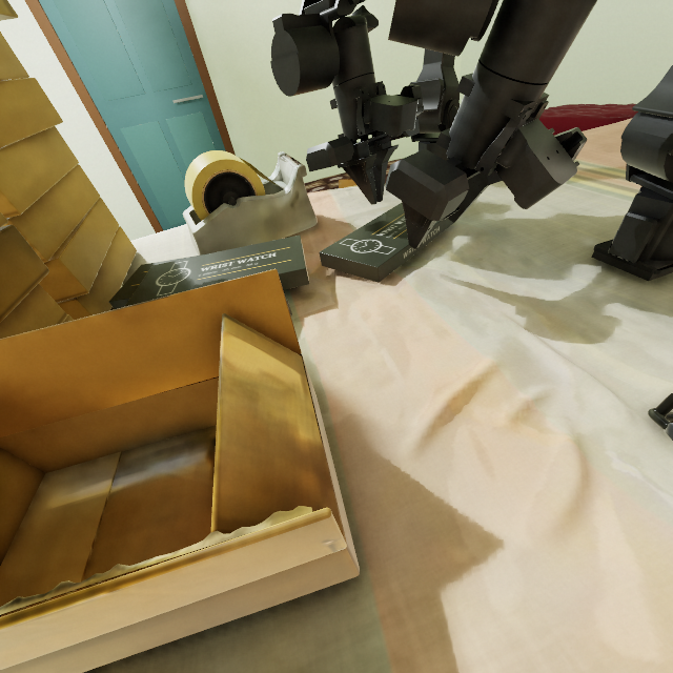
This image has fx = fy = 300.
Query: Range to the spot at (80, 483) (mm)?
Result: 204
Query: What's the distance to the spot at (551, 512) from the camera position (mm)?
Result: 154
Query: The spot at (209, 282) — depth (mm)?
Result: 331
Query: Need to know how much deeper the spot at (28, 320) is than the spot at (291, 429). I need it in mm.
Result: 78
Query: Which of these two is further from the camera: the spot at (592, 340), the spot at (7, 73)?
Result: spot at (7, 73)
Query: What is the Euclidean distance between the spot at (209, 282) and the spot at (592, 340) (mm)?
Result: 359
